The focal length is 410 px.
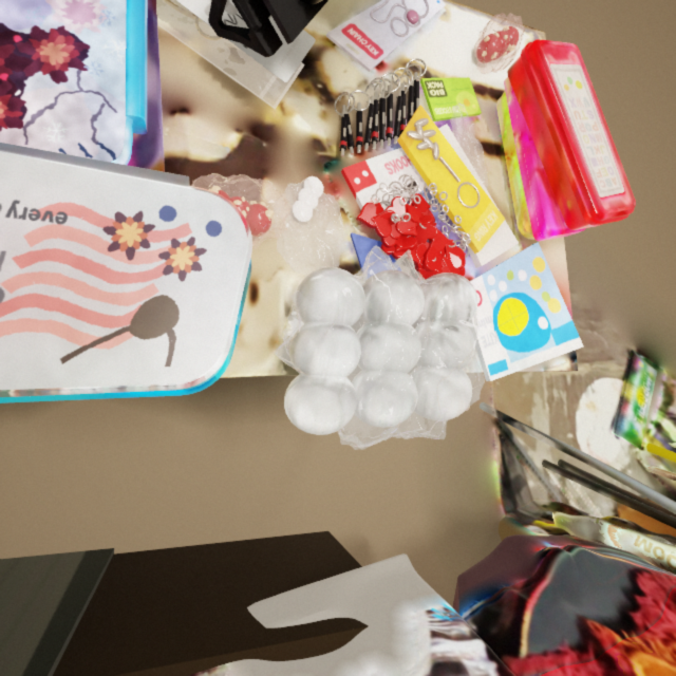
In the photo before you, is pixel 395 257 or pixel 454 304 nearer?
pixel 454 304

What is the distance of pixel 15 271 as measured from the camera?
231mm

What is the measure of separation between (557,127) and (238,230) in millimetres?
377

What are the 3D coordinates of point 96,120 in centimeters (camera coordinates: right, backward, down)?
(-16.7, -28.2, -15.0)

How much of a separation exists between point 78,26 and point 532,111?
43.7 centimetres

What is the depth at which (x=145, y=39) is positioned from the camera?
0.302m

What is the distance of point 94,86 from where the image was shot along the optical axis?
0.284 metres

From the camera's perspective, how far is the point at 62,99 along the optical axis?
277 millimetres

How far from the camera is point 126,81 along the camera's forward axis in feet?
0.955

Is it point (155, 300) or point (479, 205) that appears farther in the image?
point (479, 205)

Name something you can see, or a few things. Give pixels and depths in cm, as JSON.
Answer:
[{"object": "red pencil box", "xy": [564, 126], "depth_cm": 43.4}, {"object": "yellow-green magenta box", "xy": [514, 172], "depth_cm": 51.0}, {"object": "yellow keychain card", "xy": [423, 144], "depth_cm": 45.7}]

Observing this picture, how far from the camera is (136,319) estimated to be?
0.248 m

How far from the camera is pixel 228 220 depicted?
273mm

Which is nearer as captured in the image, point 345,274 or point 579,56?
point 345,274

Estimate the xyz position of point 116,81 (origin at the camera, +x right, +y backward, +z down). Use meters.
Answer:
(-0.157, -0.289, -0.182)

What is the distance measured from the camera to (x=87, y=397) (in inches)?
11.08

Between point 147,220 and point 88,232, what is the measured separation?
0.034 metres

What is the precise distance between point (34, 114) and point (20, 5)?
7.7 cm
